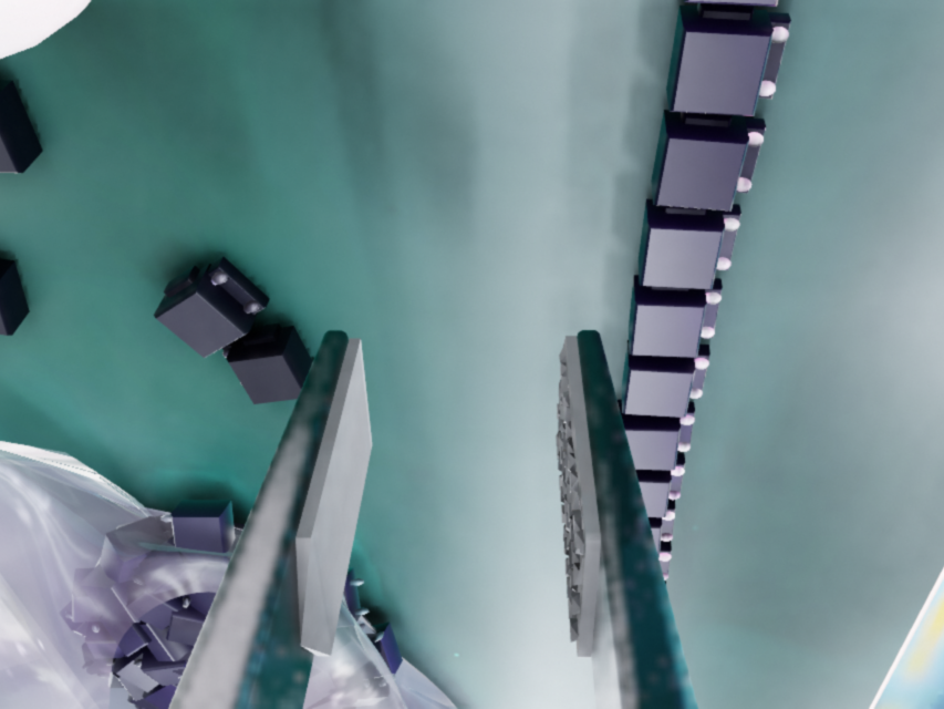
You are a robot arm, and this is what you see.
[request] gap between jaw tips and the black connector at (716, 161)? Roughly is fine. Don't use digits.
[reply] Six centimetres
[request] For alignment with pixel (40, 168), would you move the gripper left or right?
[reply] Left
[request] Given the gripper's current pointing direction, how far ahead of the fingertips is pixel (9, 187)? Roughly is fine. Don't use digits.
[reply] Five centimetres
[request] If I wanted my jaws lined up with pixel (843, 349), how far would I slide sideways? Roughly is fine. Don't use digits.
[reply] Right eight centimetres
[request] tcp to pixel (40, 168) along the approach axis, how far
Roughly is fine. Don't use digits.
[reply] Four centimetres
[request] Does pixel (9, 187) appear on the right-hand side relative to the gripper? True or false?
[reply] False
